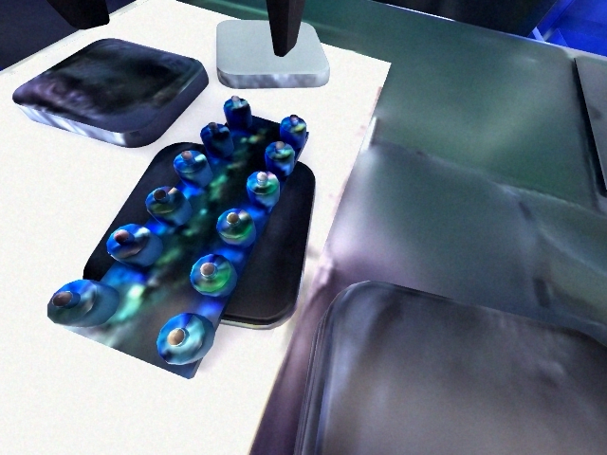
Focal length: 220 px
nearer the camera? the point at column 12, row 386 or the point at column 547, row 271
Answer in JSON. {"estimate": "point at column 12, row 386"}
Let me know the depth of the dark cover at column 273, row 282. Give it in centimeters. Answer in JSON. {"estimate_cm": 12.1}
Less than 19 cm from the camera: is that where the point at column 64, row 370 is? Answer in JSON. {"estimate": true}
